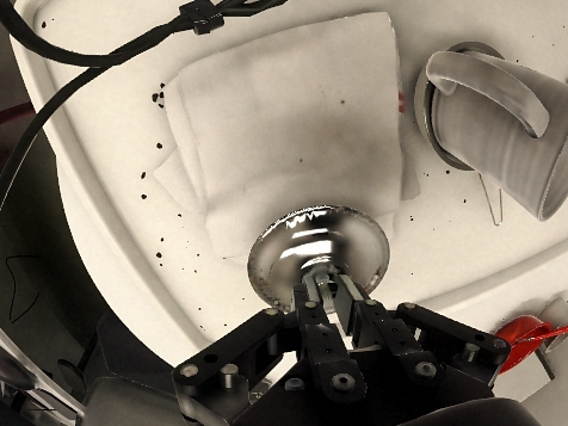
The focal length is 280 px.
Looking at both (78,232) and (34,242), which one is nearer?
(78,232)

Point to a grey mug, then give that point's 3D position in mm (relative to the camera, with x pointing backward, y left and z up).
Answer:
(506,111), at (-105, -119, 53)

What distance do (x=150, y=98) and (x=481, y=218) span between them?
322 millimetres

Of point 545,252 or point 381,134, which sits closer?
point 381,134

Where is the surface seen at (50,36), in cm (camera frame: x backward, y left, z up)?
(-13.6, 19.1, 15.1)

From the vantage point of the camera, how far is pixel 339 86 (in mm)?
161

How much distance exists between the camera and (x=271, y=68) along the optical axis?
15.9 centimetres

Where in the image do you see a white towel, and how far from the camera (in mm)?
(247,134), 179 mm

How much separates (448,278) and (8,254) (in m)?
1.950

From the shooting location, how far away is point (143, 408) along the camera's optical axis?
83.8cm

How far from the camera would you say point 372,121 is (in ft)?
0.557

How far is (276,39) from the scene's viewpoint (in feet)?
0.486

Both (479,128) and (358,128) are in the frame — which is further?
(358,128)

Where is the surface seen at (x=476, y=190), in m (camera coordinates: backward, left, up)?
(-0.219, -0.185, 0.021)

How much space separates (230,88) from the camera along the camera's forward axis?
16.3 centimetres

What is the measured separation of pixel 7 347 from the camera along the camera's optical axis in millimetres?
433

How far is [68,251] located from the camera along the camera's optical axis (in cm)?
115.8

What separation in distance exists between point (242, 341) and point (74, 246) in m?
1.509

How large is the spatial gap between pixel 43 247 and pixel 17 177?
1.488ft
